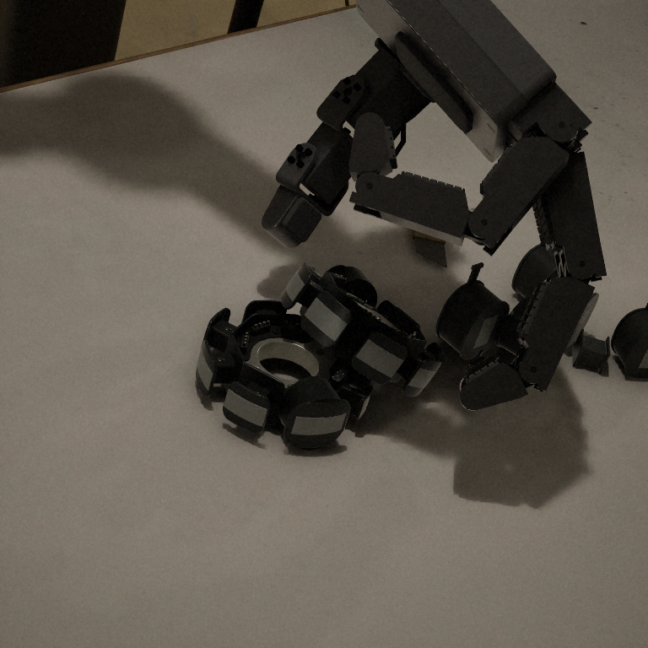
### What's the range from the camera to pixel (27,536)?
A) 1239 mm
B) 597 mm
B) 597 mm

### What's the range from the camera to the dark grey rounded drum at (478,313)?
A) 747 mm
B) 459 mm
A) 747 mm

### What's the range from the camera to the small dark flanged block at (593,355)?
A) 2710 mm
B) 786 mm
C) 423 mm
D) 1459 mm
B) 786 mm

### What's the range from the camera to the black segmented ring at (381,341)?
A) 961 mm
B) 678 mm
B) 678 mm

### What's the range from the camera to pixel (451,7)?
A) 631 mm
B) 319 mm
A) 631 mm

